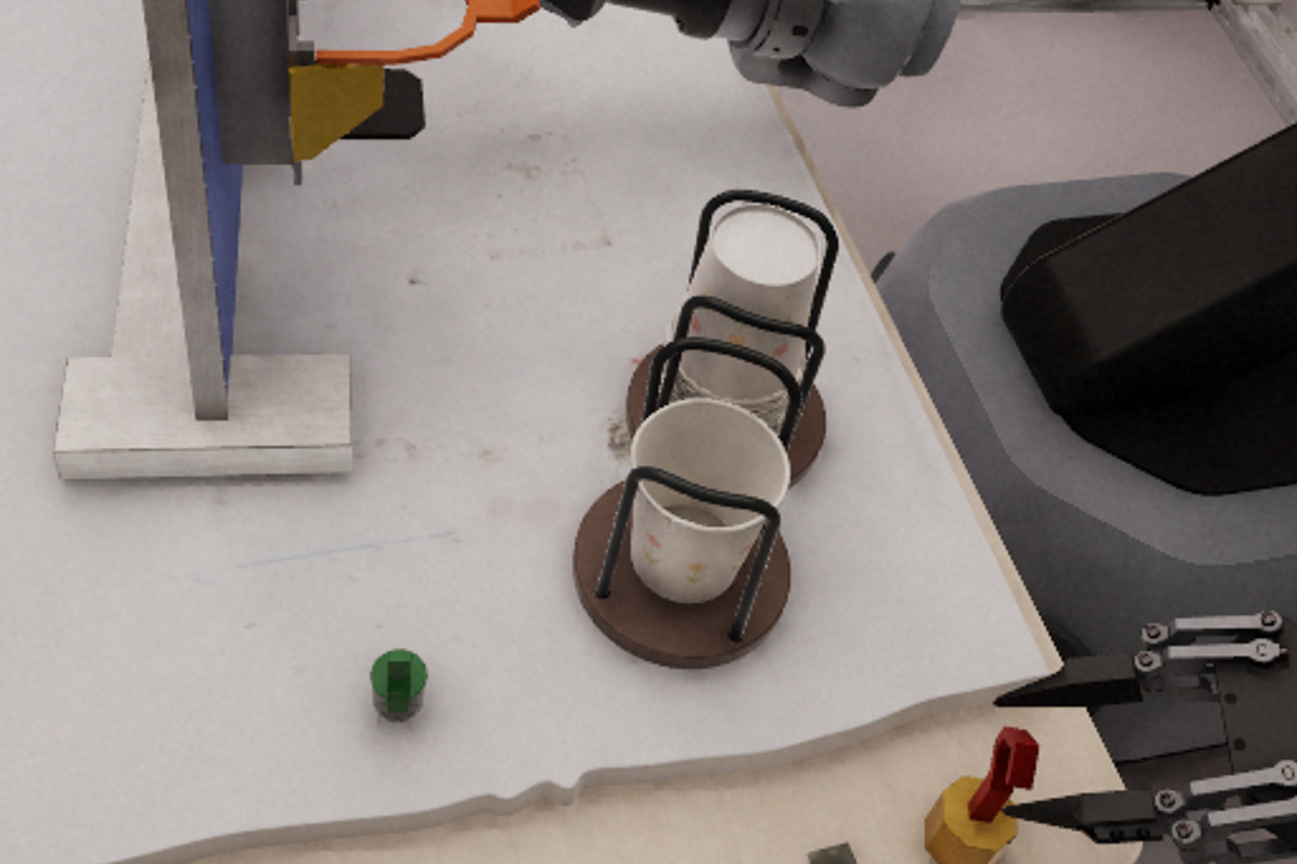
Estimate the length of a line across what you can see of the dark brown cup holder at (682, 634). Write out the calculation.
Physical size ≈ 10.6 cm
Edge pixels: (575, 541), (785, 604)
Apparent size = √((785 − 575)² + (604 − 541)²) = 219 px
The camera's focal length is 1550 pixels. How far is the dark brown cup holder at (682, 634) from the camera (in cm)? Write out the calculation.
Depth = focal length × physical size ÷ apparent size = 1550 × 10.6 ÷ 219 = 75.0 cm
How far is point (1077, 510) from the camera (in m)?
1.246
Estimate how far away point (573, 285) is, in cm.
89.2
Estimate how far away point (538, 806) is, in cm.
70.1
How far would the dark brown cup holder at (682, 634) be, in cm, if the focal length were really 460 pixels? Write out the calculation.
Depth = focal length × physical size ÷ apparent size = 460 × 10.6 ÷ 219 = 22.3 cm
